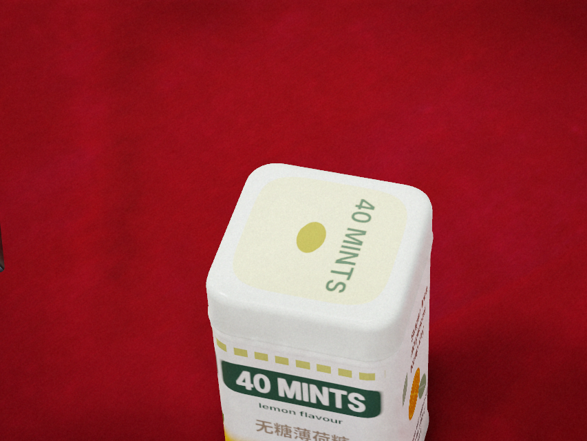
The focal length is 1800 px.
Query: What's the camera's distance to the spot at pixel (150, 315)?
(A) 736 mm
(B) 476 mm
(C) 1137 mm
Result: B
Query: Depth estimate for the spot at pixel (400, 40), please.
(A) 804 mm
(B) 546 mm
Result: B
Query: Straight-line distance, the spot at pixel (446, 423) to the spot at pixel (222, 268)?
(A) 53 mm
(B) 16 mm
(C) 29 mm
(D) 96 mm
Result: D
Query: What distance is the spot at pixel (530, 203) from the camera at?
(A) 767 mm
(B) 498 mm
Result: B
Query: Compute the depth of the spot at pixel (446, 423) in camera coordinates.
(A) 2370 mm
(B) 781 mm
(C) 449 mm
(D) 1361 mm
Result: C
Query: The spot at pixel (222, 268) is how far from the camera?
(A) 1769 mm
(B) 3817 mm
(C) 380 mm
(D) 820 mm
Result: C
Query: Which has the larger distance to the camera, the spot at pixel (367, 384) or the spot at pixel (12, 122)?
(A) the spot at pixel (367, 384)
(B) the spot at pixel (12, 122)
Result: B
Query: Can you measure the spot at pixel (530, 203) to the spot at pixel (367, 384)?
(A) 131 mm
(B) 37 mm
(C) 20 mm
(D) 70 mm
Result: A
